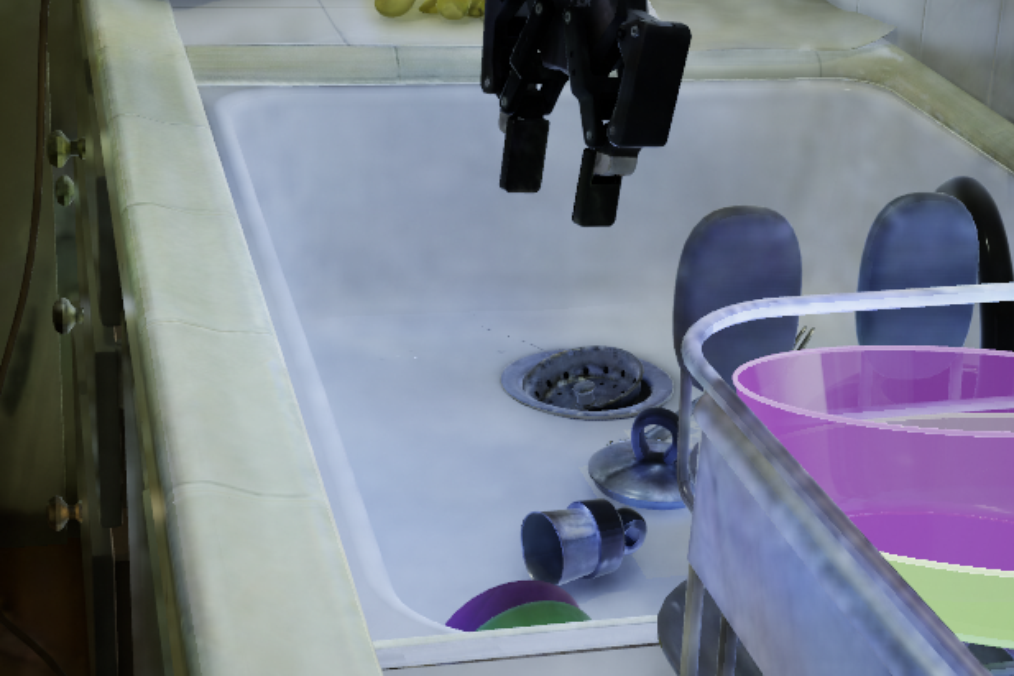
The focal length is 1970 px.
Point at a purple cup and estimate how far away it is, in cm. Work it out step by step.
Position in the image: (508, 594)
Opposite edges: (452, 615), (565, 590)
Apparent span = √((565 - 452)² + (615 - 590)²) = 116 px
Actual span ≈ 5.2 cm
Depth = focal length · actual span / apparent span = 1970 · 5.2 / 116 = 88.3 cm
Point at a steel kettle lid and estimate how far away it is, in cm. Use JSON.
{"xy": [633, 463], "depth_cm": 112.5}
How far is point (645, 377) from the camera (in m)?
1.30
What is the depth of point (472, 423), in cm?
121.0
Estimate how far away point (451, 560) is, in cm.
103.9
